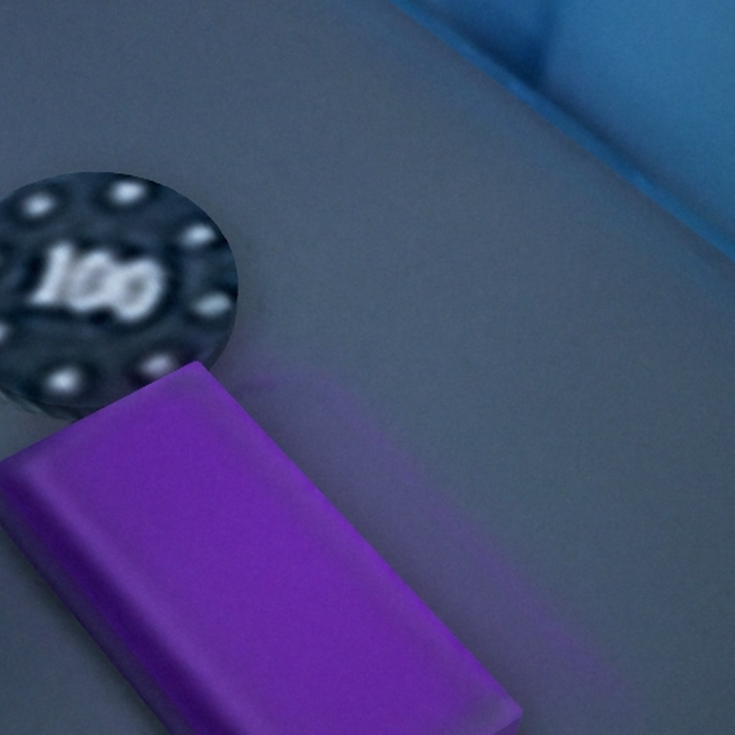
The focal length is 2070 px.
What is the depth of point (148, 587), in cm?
24.0
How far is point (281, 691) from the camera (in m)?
0.232
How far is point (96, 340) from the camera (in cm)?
26.9
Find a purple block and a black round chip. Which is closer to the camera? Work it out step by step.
Purple block: at (134, 541), depth ≈ 24.3 cm
Black round chip: at (109, 316), depth ≈ 27.1 cm
Comparison: 24.3 < 27.1
Closer to the camera: purple block
